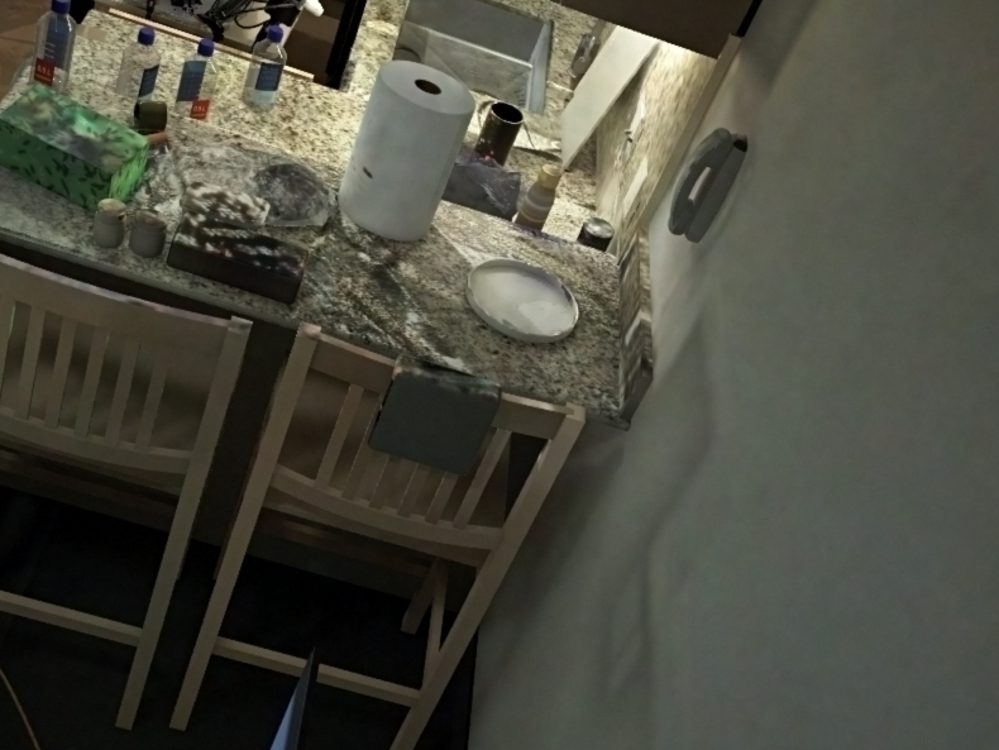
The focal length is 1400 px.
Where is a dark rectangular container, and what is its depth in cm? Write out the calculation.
Location: (211, 251)
Edges: (173, 236), (302, 278)
Span in pixels = √((302 − 173)² + (278 − 236)²) = 136 px
Real span ≈ 21.7 cm
Depth = focal length × real span / span in pixels = 1400 × 21.7 / 136 = 223.4 cm
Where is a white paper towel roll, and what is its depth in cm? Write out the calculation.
Location: (415, 166)
Edges: (373, 232), (434, 68)
Span in pixels = √((434 − 373)² + (232 − 68)²) = 175 px
Real span ≈ 31.2 cm
Depth = focal length × real span / span in pixels = 1400 × 31.2 / 175 = 249.6 cm
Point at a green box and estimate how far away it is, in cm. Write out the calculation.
Location: (44, 142)
Edges: (49, 189), (89, 108)
Span in pixels = √((89 − 49)² + (189 − 108)²) = 90 px
Real span ≈ 16.0 cm
Depth = focal length × real span / span in pixels = 1400 × 16.0 / 90 = 248.9 cm
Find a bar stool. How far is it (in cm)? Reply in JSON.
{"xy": [109, 381], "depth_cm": 249.2}
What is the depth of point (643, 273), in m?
2.533
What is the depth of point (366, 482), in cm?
251.0
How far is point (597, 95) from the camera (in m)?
3.128
